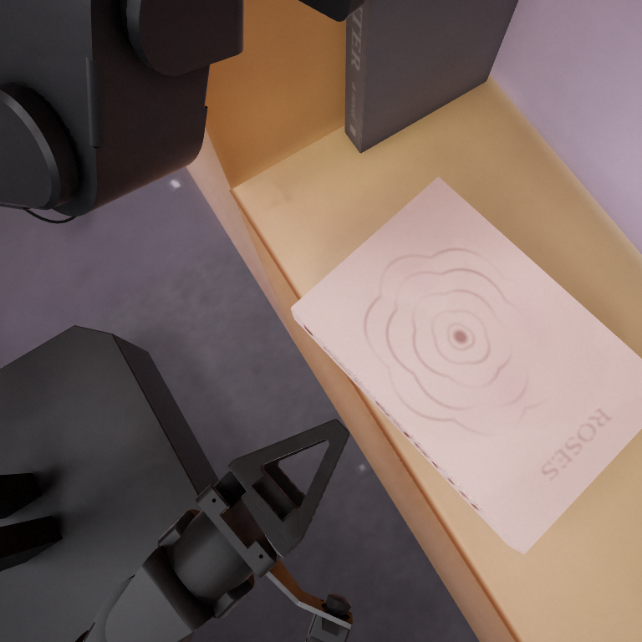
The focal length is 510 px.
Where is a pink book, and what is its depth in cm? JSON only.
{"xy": [422, 317], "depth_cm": 38.3}
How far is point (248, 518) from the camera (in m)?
0.374
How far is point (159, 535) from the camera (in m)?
0.980
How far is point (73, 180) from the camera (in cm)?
18.1
